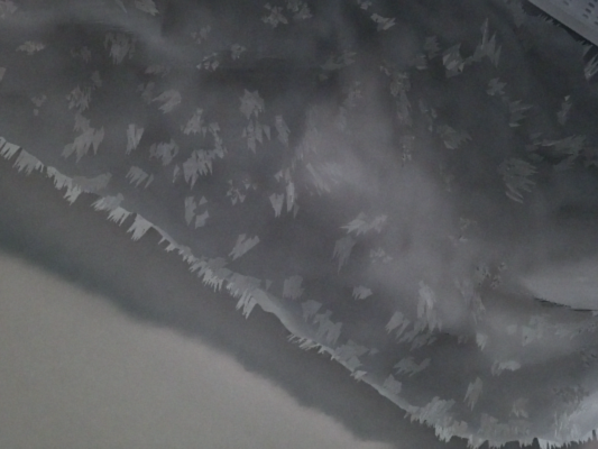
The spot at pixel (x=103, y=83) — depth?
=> 586 mm
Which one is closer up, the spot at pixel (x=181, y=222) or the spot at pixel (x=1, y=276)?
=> The spot at pixel (x=181, y=222)
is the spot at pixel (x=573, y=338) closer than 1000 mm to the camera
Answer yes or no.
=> Yes
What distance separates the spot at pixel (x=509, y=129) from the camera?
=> 609 mm
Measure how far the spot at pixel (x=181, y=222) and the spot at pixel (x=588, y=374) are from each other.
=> 114 mm
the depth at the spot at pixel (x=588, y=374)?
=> 629 mm
